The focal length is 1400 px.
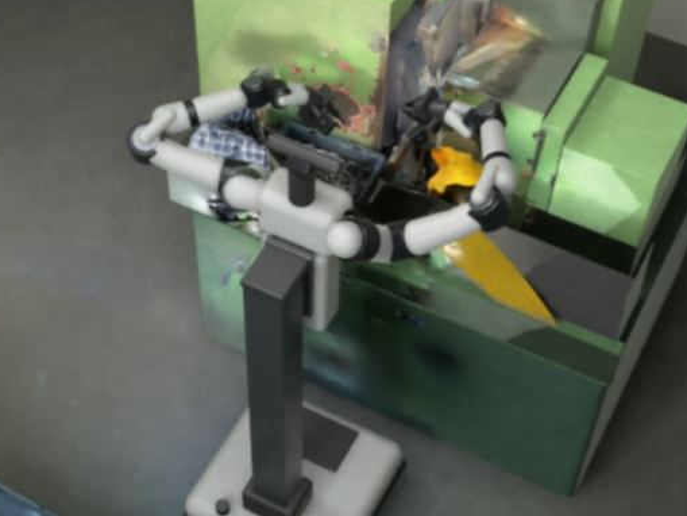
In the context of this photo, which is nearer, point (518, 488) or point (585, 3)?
point (585, 3)

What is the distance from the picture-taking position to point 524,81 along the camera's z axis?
3.408 m

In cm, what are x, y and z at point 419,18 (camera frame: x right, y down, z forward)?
(19.4, -61.5, 358.2)

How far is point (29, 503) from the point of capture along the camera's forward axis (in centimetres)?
388.0

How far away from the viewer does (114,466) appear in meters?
4.150

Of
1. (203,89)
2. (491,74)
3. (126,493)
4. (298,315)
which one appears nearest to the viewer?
(298,315)

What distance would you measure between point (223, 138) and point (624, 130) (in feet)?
3.235

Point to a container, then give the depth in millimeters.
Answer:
(294, 127), 3706 millimeters

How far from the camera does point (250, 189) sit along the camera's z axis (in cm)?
309.6

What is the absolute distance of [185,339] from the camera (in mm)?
4442

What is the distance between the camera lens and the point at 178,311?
451.1cm

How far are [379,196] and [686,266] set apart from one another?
65.18 inches

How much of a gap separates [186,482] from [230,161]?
1281 millimetres

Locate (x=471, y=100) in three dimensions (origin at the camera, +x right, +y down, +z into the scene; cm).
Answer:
(31.1, -38.2, 339.2)

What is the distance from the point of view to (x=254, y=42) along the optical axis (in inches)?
141.15

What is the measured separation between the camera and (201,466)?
4.159 metres

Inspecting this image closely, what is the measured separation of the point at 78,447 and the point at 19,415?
223 mm

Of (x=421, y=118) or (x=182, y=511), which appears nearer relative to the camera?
(x=421, y=118)
